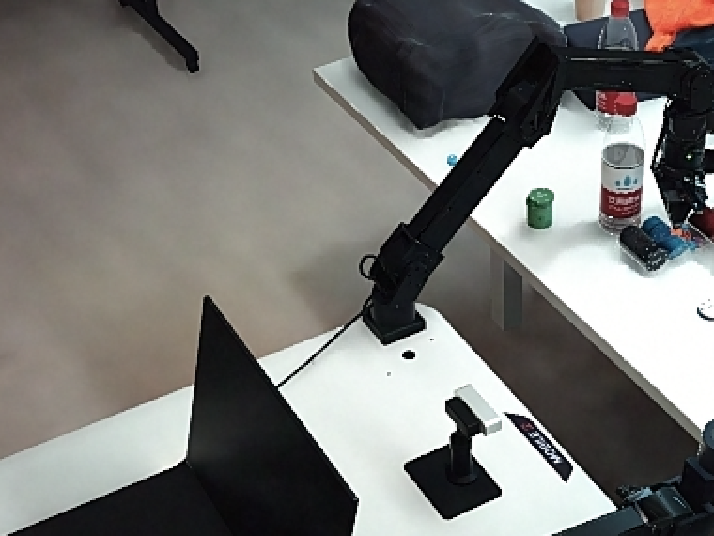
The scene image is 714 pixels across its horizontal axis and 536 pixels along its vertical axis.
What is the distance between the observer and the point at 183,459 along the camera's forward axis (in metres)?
1.890

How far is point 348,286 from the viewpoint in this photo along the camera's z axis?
3348 millimetres

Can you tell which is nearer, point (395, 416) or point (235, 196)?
point (395, 416)

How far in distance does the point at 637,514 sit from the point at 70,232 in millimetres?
2302

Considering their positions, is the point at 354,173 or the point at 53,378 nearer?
the point at 53,378

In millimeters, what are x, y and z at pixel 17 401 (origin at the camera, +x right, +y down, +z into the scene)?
(-703, 278, 3124)

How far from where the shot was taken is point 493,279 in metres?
3.146

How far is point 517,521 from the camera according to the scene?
178.0cm

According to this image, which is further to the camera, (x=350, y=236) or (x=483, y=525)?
(x=350, y=236)

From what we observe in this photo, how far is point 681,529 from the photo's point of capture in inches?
59.74

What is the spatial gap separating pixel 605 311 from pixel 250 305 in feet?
4.502

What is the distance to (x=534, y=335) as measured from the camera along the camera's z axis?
3174 millimetres

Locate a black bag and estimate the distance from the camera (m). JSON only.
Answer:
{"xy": [455, 42], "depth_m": 2.390}

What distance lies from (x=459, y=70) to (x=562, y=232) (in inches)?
13.53

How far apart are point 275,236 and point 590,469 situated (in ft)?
3.391

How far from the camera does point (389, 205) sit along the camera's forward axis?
3.580 m

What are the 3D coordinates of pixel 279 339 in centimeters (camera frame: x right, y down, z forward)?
(-16.8, 15.4, 322.2)

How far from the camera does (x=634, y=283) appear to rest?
2123mm
